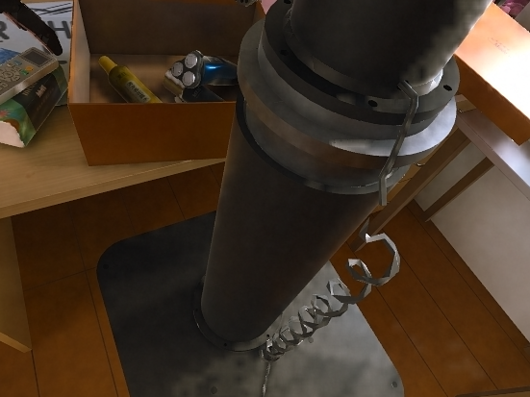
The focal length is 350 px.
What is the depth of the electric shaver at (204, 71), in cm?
53.7
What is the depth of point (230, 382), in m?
0.698
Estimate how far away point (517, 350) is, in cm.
127.6
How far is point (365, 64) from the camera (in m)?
0.208
